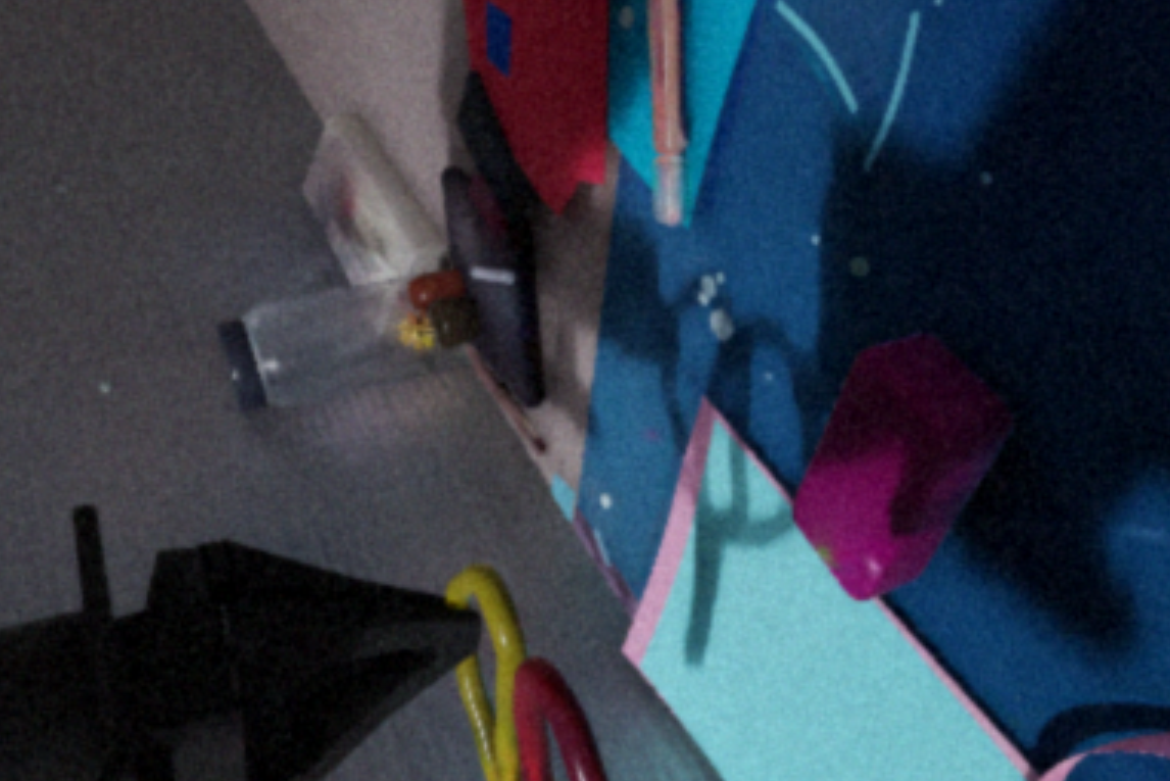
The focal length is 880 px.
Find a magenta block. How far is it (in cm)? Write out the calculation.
Location: (908, 405)
Edges: (827, 424), (961, 510)
Span in the image = √((961 - 827)² + (510 - 424)²) = 159 px
Actual span ≈ 5.0 cm
Distance = focal length × actual span / span in the image = 880 × 5.0 / 159 = 27.7 cm
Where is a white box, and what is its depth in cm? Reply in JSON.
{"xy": [341, 191], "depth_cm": 79.1}
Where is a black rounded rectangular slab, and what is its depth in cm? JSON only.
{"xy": [516, 338], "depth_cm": 58.7}
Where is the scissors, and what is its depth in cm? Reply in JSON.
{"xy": [534, 684], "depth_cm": 20.6}
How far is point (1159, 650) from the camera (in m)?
0.243
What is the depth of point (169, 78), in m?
1.027
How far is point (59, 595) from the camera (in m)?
0.536
